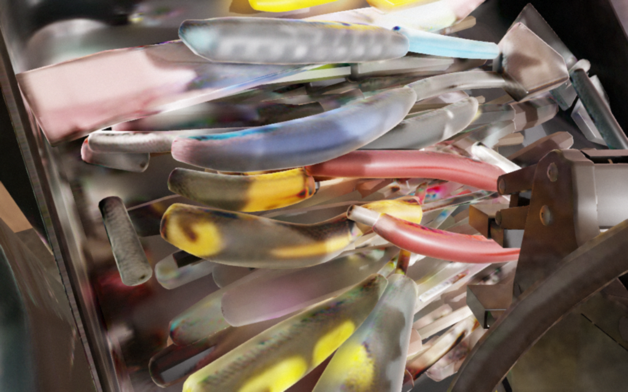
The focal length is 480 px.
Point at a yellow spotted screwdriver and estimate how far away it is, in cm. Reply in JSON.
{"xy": [302, 348], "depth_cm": 16.3}
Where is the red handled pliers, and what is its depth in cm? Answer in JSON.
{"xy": [473, 171], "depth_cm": 22.3}
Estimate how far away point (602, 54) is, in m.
0.337
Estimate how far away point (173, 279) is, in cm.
23.1
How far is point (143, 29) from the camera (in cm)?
24.3
